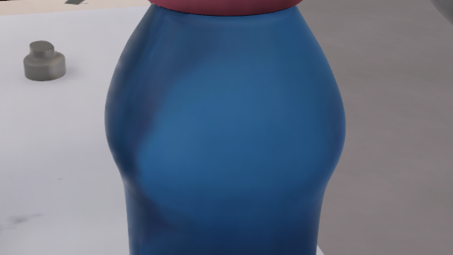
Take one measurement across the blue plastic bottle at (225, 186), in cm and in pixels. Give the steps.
Physical size ≈ 4.2 cm
Edge pixels: (123, 188), (327, 185)
Apparent size = √((327 - 123)² + (188 - 185)²) = 204 px
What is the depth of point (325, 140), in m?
0.130
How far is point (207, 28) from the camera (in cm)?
13.3
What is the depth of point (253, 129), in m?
0.124
